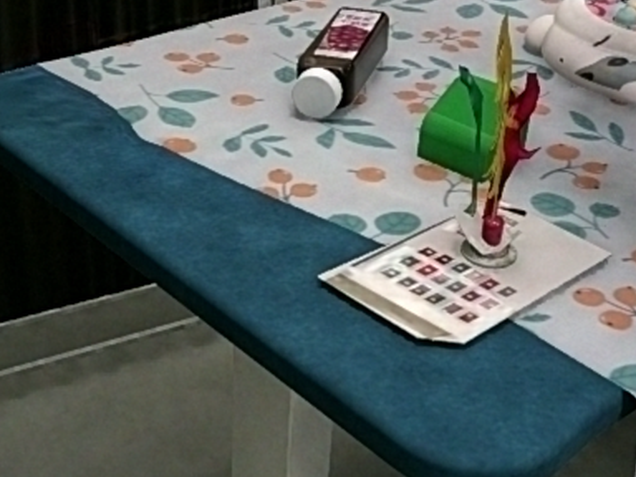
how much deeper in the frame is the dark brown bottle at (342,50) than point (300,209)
approx. 14.4 cm
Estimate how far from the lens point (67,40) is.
approx. 147.7 cm
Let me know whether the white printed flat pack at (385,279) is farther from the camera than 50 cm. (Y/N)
Y
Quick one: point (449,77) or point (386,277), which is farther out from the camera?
point (449,77)
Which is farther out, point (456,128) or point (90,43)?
point (90,43)
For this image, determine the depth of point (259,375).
approx. 89.8 cm
